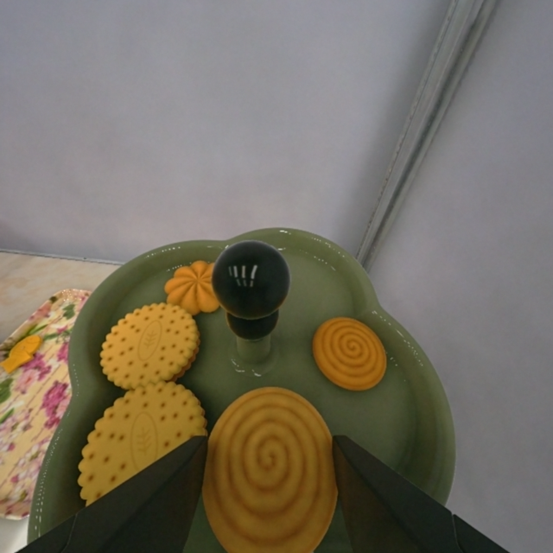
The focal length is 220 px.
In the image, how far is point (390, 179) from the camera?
318 millimetres

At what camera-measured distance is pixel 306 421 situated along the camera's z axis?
73 mm

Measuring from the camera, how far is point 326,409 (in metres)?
0.114

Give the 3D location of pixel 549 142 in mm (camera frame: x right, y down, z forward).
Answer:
(187, -92, 152)

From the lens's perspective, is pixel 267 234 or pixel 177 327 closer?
pixel 177 327

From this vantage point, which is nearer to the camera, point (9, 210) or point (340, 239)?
point (340, 239)

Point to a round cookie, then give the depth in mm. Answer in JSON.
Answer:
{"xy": [168, 352], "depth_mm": 115}

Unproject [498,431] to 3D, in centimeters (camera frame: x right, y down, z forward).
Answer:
(16.6, 11.6, 16.6)

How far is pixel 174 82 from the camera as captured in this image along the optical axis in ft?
0.939

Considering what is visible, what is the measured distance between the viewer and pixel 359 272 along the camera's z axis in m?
0.158

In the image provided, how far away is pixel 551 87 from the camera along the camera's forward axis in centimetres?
15.4

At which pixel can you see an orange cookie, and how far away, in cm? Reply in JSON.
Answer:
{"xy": [254, 448], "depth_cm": 6.7}

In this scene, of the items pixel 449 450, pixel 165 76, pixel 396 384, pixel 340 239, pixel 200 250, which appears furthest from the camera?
pixel 340 239

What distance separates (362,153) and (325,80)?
0.103 meters

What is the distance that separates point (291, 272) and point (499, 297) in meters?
0.166

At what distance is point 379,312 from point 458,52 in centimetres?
28.9

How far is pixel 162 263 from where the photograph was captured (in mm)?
159

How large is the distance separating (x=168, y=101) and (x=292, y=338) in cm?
35.7

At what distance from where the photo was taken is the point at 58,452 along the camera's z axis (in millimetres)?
86
